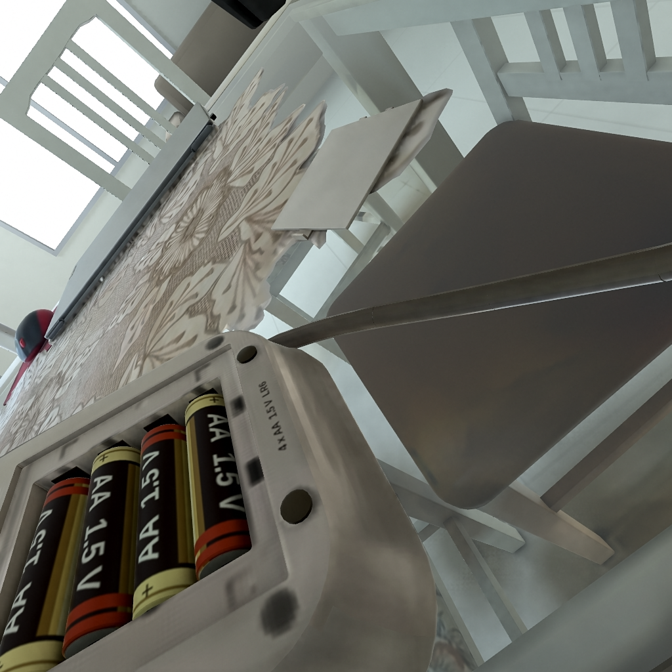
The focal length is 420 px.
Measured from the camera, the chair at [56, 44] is 102.1cm away.
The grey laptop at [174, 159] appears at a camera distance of 54.0cm.
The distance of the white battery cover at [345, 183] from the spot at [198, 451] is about 14.2cm.
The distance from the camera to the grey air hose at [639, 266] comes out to 8.5cm.
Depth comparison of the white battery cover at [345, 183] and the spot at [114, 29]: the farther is the spot at [114, 29].
